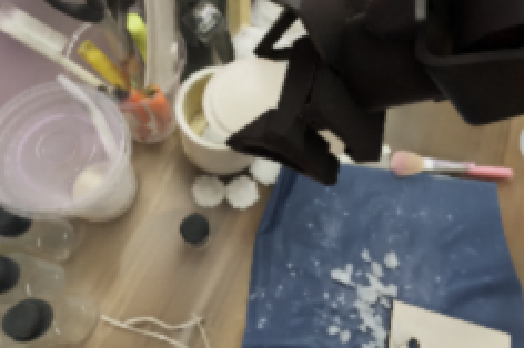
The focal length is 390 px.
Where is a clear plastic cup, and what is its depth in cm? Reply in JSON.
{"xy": [65, 145], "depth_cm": 26.6}
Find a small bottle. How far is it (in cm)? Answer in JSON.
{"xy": [54, 244], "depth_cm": 30.9}
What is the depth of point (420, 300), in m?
0.34
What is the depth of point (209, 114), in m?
0.30
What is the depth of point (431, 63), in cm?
16.5
